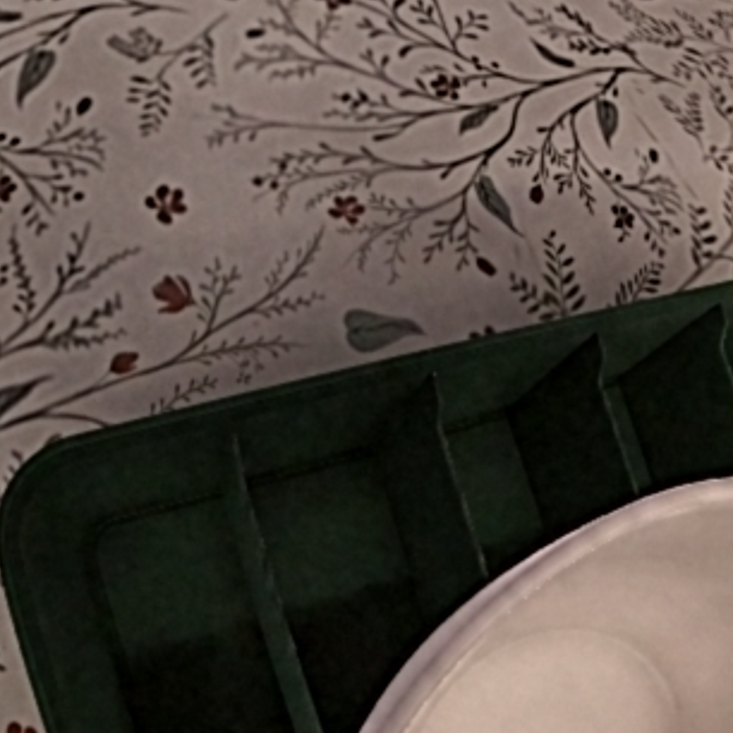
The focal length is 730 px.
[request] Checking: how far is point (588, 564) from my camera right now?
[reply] 11 cm
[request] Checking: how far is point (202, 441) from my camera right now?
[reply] 19 cm
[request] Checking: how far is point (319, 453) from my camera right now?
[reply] 26 cm
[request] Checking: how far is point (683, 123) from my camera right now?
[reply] 37 cm
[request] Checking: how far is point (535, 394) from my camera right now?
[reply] 26 cm
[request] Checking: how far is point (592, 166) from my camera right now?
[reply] 34 cm
